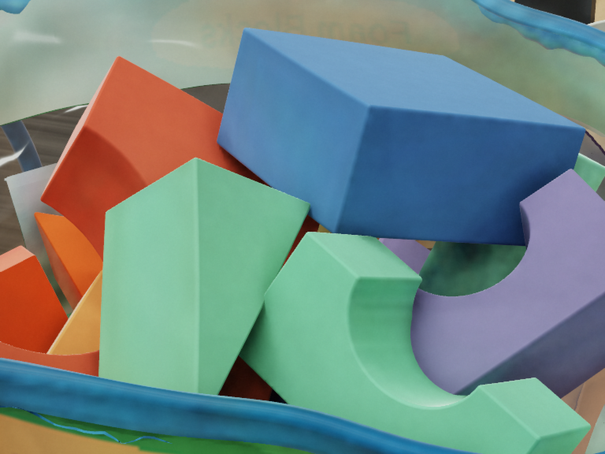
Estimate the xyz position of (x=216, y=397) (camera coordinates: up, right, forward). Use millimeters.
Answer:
(-34, -17, 295)

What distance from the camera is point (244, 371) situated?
394 mm

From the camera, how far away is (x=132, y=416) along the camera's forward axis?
11.58 inches

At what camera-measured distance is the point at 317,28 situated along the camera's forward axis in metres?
0.511

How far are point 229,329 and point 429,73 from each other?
0.119 m

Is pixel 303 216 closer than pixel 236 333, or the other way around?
pixel 236 333

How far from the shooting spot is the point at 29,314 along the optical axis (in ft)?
1.454

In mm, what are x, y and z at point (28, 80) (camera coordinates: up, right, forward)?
(50, -94, 501)

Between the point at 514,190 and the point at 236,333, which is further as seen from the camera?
the point at 514,190

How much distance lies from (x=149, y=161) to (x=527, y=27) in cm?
13.5

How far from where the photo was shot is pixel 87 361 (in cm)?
37.2

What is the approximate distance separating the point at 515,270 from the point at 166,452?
0.122 metres

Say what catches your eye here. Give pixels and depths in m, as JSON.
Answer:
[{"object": "blue block", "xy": [311, 145], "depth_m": 0.391}, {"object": "light green block", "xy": [185, 266], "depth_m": 0.353}]

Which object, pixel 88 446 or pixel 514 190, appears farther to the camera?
pixel 514 190

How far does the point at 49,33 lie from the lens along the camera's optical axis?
50.3 centimetres

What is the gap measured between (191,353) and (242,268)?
0.099ft

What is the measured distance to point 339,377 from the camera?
350 millimetres

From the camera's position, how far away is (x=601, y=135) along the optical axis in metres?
0.493
